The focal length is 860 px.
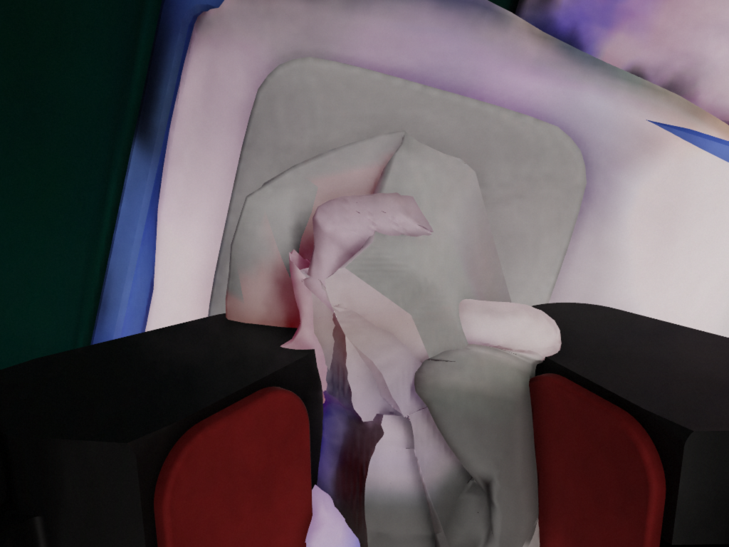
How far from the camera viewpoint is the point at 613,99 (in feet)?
0.675

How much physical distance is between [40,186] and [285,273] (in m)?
0.169

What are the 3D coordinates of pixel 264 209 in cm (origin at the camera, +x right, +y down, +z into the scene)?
(-1.7, -1.1, 14.3)

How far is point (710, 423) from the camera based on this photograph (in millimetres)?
113

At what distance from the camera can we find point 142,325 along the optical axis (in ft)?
0.847

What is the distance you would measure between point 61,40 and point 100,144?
34 millimetres

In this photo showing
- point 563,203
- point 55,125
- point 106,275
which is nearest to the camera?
point 563,203

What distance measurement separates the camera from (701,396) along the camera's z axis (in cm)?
12.0

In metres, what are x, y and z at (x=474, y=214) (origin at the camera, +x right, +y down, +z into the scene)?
(0.018, -0.010, 0.140)

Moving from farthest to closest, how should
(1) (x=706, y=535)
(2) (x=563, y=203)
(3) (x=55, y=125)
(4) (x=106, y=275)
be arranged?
(3) (x=55, y=125) > (4) (x=106, y=275) > (2) (x=563, y=203) > (1) (x=706, y=535)

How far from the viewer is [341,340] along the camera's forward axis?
0.131 m

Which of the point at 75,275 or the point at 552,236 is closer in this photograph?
the point at 552,236

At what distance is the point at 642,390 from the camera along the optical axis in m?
0.122

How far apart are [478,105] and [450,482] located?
0.333ft

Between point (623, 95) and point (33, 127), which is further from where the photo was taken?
point (33, 127)

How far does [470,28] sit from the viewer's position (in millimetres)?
206

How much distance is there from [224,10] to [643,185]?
0.112m

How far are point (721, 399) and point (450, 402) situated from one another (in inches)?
1.48

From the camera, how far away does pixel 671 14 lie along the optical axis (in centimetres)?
21.4

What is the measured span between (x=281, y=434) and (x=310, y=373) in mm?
12

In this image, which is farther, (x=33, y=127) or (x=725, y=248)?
(x=33, y=127)

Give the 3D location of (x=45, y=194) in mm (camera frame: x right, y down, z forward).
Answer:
(-105, -26, 281)

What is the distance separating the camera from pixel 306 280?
0.127m
